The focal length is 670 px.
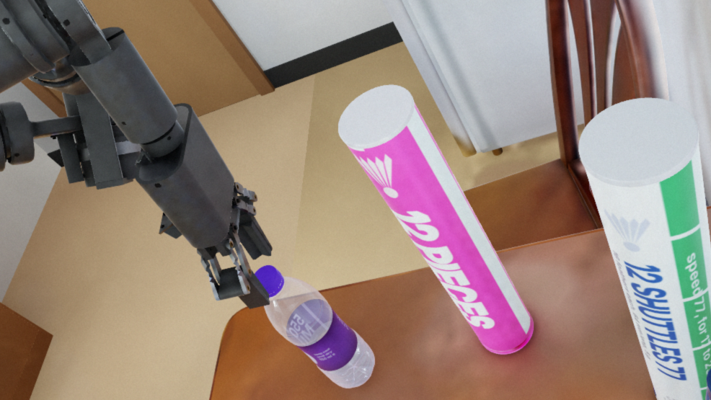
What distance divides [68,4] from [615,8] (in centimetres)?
68.9

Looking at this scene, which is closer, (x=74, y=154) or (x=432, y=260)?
(x=432, y=260)

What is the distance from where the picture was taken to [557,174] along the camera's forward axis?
1.386m

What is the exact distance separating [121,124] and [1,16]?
0.394 feet

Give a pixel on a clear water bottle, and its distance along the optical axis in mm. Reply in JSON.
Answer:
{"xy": [342, 363], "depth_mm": 813}

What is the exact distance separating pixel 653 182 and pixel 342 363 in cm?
50.6

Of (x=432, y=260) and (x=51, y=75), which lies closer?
(x=51, y=75)

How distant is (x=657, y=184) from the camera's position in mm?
398

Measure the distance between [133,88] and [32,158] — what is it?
9.87 inches

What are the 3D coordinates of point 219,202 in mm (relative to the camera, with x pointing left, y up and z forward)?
(123, -3, 606)

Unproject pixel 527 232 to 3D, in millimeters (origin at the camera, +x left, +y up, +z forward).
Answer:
(-343, -65, 1330)

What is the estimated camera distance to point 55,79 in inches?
21.61

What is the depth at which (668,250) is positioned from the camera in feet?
1.469

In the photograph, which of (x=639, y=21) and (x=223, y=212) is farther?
(x=639, y=21)

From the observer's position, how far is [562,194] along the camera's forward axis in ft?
4.423

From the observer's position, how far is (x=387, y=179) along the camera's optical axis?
575 millimetres

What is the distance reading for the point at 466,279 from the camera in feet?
2.246

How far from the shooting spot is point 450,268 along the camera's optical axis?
671 mm
